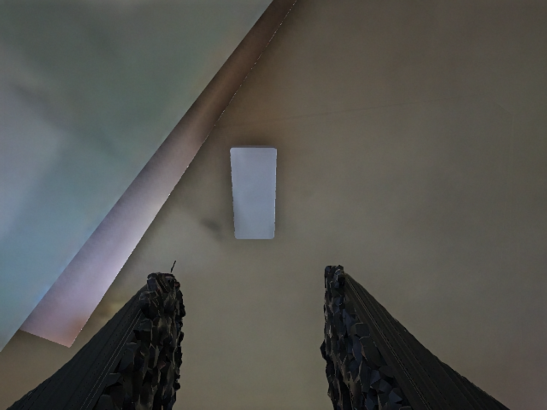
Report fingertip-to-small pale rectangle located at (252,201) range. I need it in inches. about 1.8 in
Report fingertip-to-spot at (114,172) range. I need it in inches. about 2.0 in
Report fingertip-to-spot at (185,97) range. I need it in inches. about 1.9 in
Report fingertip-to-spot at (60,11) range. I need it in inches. about 2.8 in
